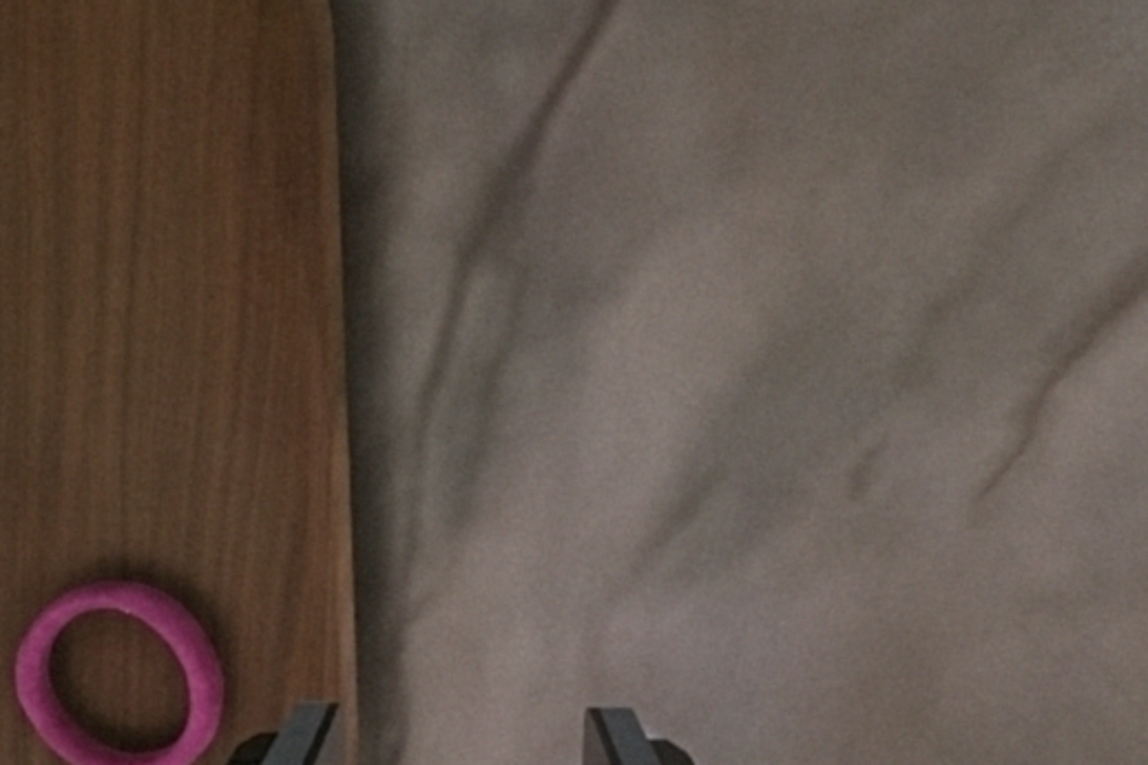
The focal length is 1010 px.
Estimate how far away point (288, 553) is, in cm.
18.7
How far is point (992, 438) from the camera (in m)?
0.165
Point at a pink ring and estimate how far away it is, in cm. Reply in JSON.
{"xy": [96, 761], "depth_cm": 19.7}
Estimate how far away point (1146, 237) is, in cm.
15.4
